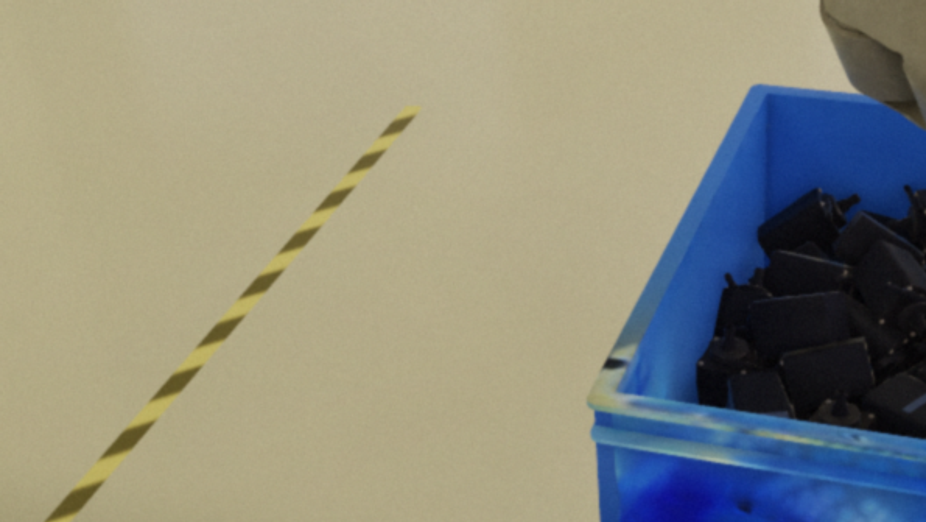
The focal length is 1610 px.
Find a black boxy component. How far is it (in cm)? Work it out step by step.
Position in the image: (898, 279)
Opposite edges: (871, 313), (923, 271)
Size in pixels = √((923 − 871)² + (313 − 271)²) = 67 px
Real size ≈ 5.4 cm
Distance = focal length × real size ÷ size in pixels = 1610 × 5.4 ÷ 67 = 129.8 cm
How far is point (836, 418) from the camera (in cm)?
115.6
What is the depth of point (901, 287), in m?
1.228
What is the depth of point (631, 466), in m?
1.050
